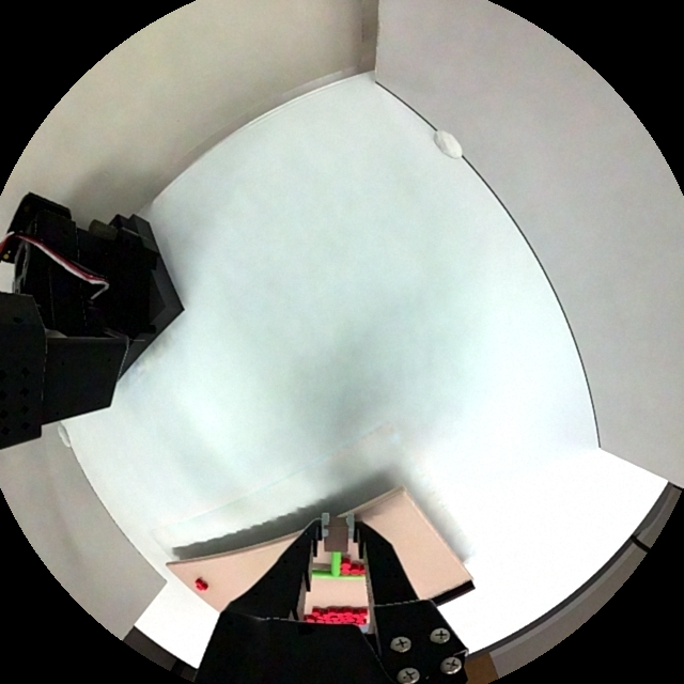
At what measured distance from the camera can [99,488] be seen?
0.454ft

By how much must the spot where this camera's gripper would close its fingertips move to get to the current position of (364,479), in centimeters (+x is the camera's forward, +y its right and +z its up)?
(1.9, 0.5, 1.5)

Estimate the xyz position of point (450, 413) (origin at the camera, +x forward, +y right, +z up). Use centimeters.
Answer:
(12.2, 5.6, -3.7)

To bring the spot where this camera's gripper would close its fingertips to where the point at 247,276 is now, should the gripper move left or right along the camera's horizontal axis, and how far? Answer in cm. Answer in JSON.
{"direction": "left", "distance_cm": 5.7}

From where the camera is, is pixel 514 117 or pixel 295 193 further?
pixel 295 193

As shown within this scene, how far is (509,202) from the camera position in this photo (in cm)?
11.0

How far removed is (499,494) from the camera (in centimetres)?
12.0

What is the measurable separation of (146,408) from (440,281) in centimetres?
19.5

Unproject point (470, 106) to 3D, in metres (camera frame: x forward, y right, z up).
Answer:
(0.081, 0.067, 0.123)

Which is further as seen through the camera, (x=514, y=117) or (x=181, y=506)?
(x=181, y=506)

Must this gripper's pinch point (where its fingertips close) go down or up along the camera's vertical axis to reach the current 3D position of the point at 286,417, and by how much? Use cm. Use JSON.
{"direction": "up", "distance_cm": 5.0}

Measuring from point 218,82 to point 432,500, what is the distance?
30.2 cm

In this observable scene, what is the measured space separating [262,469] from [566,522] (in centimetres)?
24.9

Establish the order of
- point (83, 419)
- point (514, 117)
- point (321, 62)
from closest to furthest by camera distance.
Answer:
1. point (514, 117)
2. point (321, 62)
3. point (83, 419)

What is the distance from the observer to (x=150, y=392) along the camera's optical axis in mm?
131

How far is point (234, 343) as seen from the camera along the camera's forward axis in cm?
12.7

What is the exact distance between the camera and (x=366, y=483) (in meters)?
0.125

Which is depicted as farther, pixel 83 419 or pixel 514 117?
pixel 83 419

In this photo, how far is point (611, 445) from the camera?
99mm

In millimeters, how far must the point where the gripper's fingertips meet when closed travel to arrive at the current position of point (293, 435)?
56

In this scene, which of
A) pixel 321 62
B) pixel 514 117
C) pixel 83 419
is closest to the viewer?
pixel 514 117

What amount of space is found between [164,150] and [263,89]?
0.088m

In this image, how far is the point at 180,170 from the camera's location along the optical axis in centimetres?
14.8

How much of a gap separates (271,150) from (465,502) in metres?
0.248

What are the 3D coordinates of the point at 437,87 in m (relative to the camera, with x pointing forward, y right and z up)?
(0.086, 0.054, 0.144)

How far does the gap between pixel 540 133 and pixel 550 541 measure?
0.931 ft

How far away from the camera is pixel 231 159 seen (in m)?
0.126
